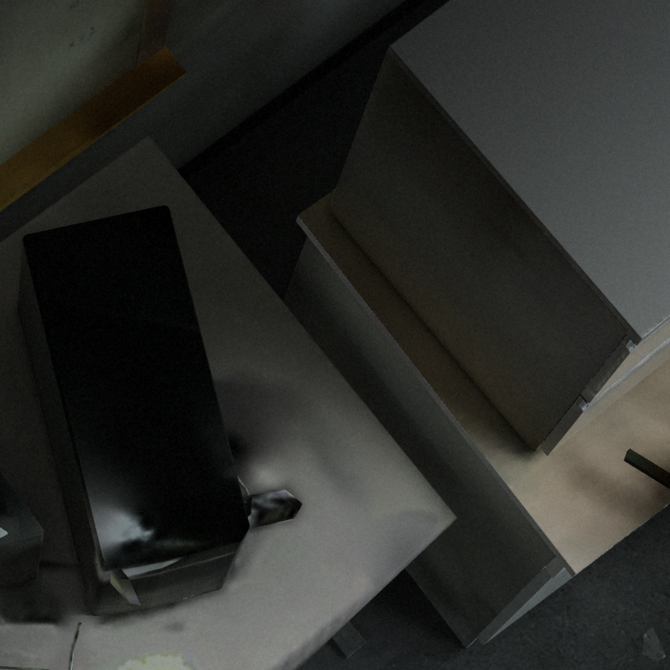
Camera-to-surface at x=416, y=178 range, in meters? Answer in a sentence.
Its depth is about 4.16 m.

Can you tell how far the surface at x=425, y=181 is from the camera, in meters? Tell me briefly.
4.14 m, roughly.

Based on this photo, what's the distance between the surface at x=580, y=37 and the surface at x=416, y=178, in meters? Tell me briefly.
Best guess: 0.33 m.

Determine whether the surface at x=611, y=250 is positioned farther from the camera than the surface at x=351, y=127. Answer yes or no.
No.

So how far is the surface at x=488, y=309 from the surface at x=425, y=181, in meters? Tell me briefly.
About 0.23 m apart.

I'm wondering how far the surface at x=465, y=389 is from the surface at x=351, y=127. I need it in meters. Tell me briefly.
roughly 1.13 m

